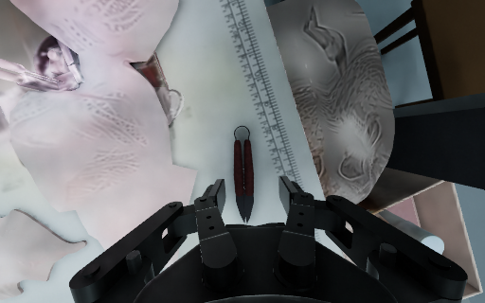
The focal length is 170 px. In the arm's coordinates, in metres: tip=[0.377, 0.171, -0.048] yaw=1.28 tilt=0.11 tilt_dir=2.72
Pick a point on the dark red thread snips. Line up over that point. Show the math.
Dark red thread snips: at (247, 199)
Going straight down, the gripper lands at: (251, 183)
Gap right in the image ≈ -0.005 m
Gap up in the image ≈ -0.017 m
Image right, in the arm's axes = (cos(yaw), sin(yaw)) = (cos(1.28), sin(1.28)) = (0.287, 0.958)
Image up, in the arm's axes = (-sin(yaw), cos(yaw)) = (-0.958, 0.287)
Move = gap right × image right + gap up × image up = -0.005 × (0.287, 0.958) + (-0.017) × (-0.958, 0.287) = (0.015, -0.010) m
Target = tip + move = (0.377, 0.171) + (0.015, -0.010) = (0.392, 0.161) m
Distance to move = √(0.015² + (-0.010)²) = 0.018 m
Already lined up (within 0.02 m)? 0.018 < 0.02, so yes
